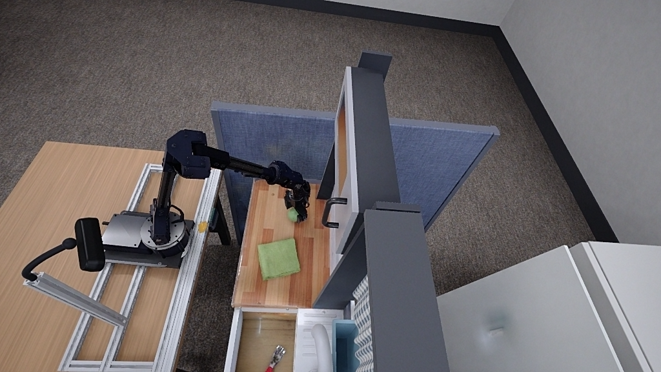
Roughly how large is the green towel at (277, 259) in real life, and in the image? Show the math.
True size ~ 10.4 cm
Edges: (259, 263), (296, 255)
Apparent size = sqrt((296 - 259)**2 + (263 - 255)**2) = 38 px
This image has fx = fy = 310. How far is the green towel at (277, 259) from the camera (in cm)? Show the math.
Depth = focal length * true size / apparent size = 310 * 10.4 / 38 = 84.8 cm
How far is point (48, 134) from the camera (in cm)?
162.4
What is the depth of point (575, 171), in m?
1.895
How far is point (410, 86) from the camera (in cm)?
228.1
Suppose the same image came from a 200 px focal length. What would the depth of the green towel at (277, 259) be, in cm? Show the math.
Depth = focal length * true size / apparent size = 200 * 10.4 / 38 = 54.7 cm
